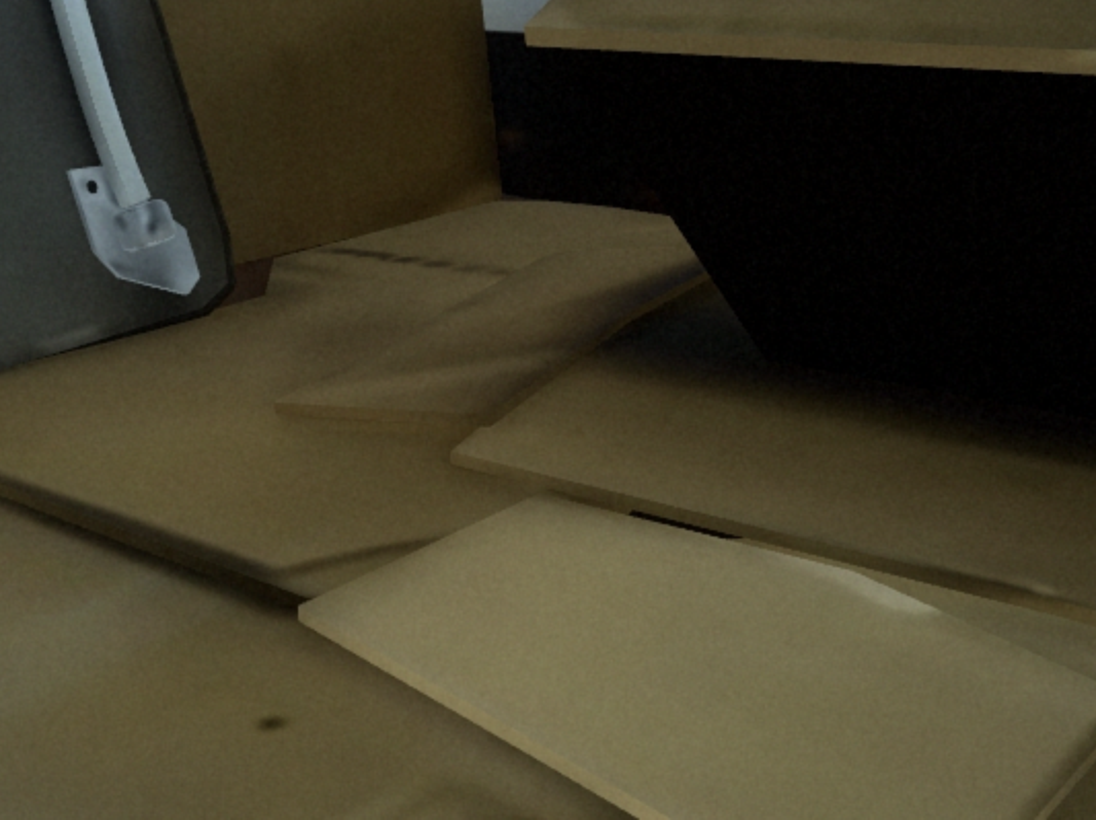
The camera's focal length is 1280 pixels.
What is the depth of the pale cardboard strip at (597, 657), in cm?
33.6
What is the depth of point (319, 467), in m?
0.486
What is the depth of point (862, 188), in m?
0.464
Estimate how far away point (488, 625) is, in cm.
36.6
